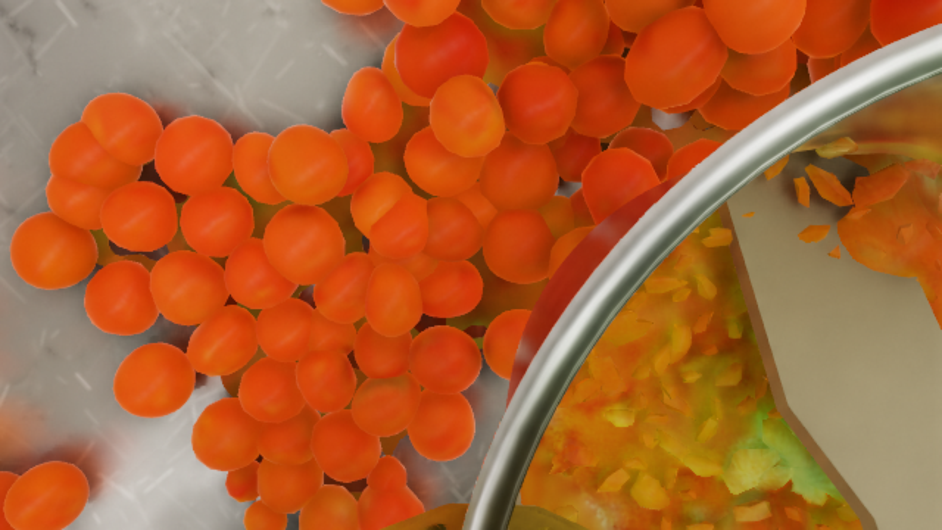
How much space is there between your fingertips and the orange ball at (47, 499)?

approximately 0.256 metres

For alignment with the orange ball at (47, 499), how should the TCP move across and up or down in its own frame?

left: 0.187 metres, then down: 0.123 metres

